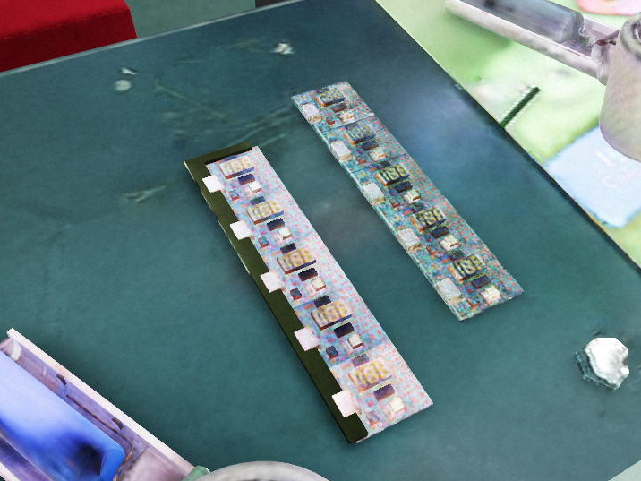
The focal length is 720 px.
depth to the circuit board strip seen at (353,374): 25.0cm.
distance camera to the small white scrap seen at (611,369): 25.8cm.
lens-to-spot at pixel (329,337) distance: 26.2cm.
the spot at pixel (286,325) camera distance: 26.1cm.
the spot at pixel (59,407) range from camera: 21.2cm.
